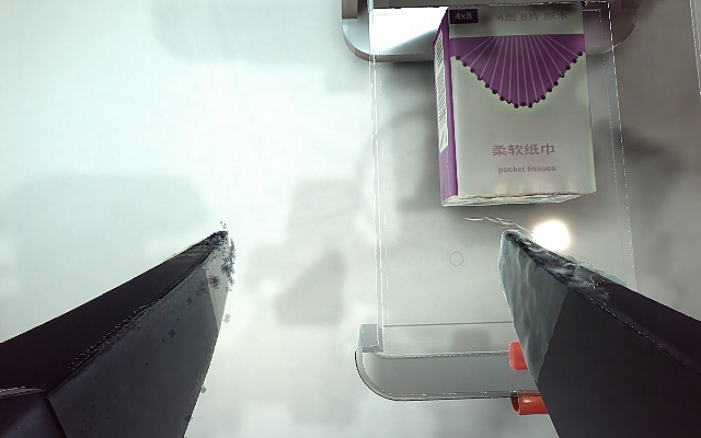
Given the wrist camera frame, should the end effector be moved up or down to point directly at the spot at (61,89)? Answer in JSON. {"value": "up"}
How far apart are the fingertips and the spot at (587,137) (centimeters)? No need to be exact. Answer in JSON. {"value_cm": 11}
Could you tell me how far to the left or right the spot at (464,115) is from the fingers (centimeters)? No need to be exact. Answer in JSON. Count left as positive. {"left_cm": -4}
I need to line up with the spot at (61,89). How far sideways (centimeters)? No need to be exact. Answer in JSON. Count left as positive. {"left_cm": 14}
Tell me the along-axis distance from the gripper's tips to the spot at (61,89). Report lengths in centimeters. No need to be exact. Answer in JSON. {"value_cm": 11}
